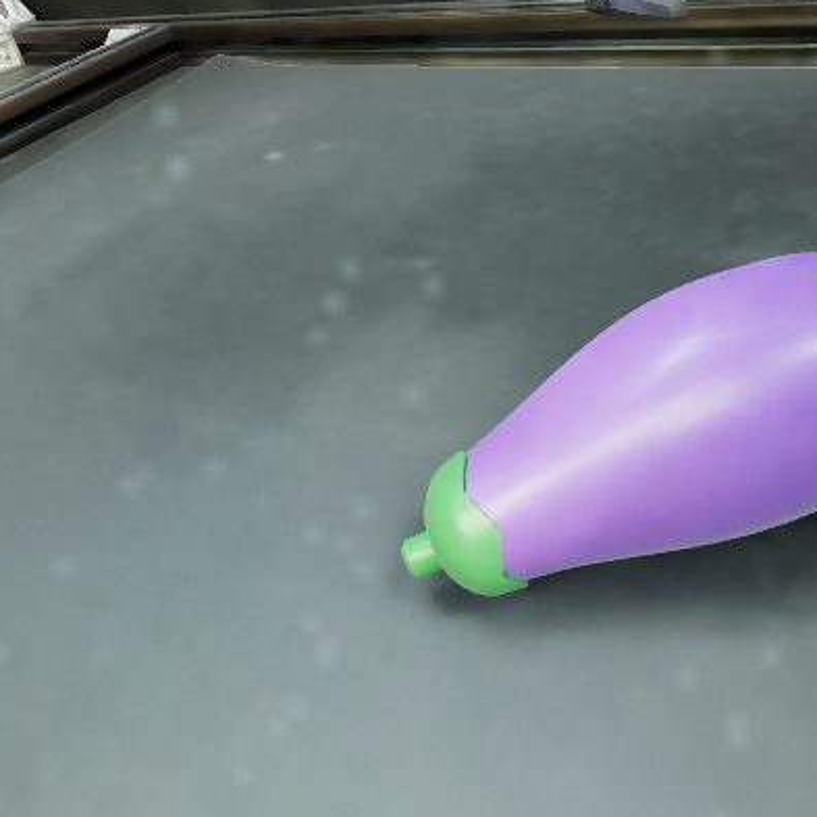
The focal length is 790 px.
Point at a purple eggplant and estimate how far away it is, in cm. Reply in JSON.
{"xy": [730, 362], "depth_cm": 9.7}
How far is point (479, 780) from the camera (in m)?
0.10
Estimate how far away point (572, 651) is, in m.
0.11
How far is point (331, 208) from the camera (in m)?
0.23
